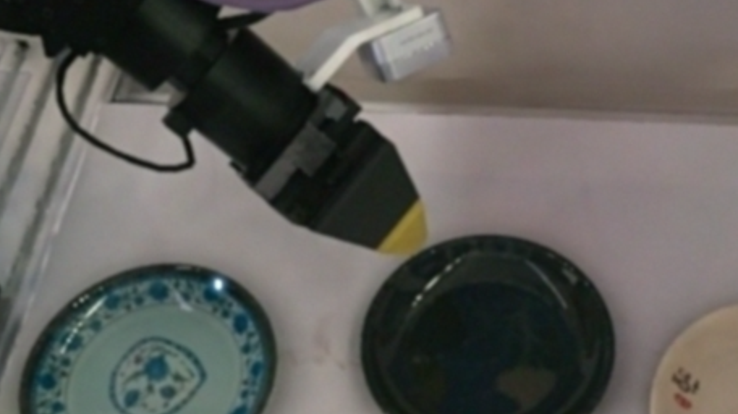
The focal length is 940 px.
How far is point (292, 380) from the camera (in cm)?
57.2
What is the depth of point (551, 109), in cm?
72.1
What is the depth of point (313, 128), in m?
0.442
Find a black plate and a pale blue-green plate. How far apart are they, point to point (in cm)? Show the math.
Black plate: at (505, 385), depth ≈ 55.9 cm
Pale blue-green plate: at (199, 392), depth ≈ 56.3 cm
Gap across the image ≈ 18.3 cm
Depth gap = 56.3 - 55.9 = 0.4 cm
Total distance = √(gap across the image² + depth gap²) = √(18.3² + 0.4²) = 18.3 cm
